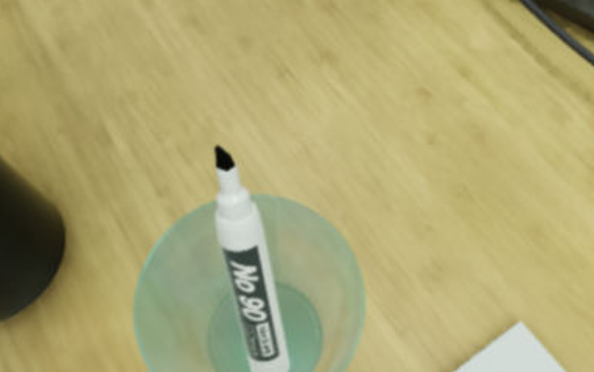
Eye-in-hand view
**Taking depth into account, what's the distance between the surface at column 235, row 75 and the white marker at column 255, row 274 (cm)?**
About 17.1 cm

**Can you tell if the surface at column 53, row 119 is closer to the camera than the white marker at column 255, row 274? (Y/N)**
N

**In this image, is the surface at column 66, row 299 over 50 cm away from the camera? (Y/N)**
N

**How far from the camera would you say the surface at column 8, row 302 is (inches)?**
About 8.4 in

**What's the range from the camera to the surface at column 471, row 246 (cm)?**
About 24.5 cm

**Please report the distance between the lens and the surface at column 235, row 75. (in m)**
About 0.300 m

